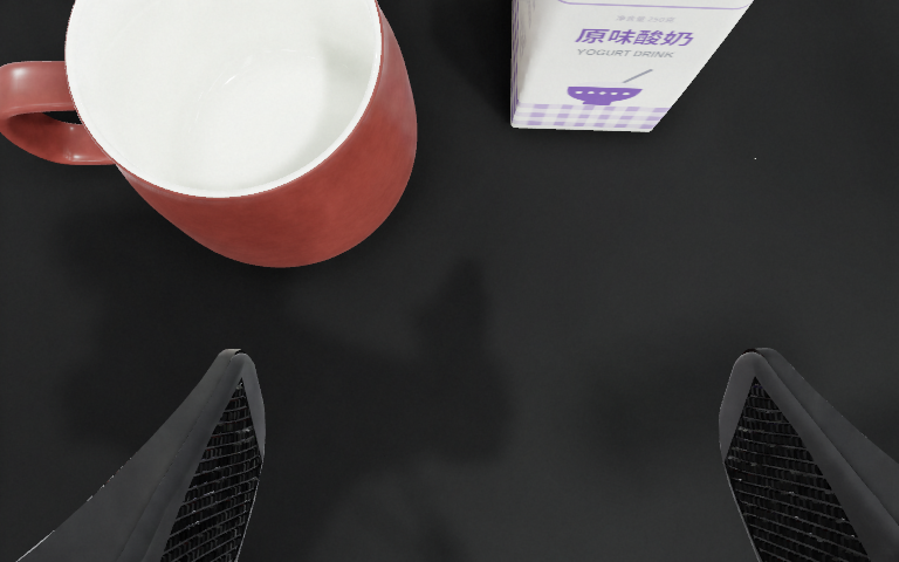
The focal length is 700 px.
Pixel (388, 427) is positioned to the gripper's left.
Pixel (164, 52) is positioned to the gripper's left.
Pixel (135, 437) is positioned to the gripper's left.
The gripper's remaining advance to be level with pixel (388, 427) is 3.2 inches.
Looking through the camera, pixel (135, 437) is about 9.7 inches away.
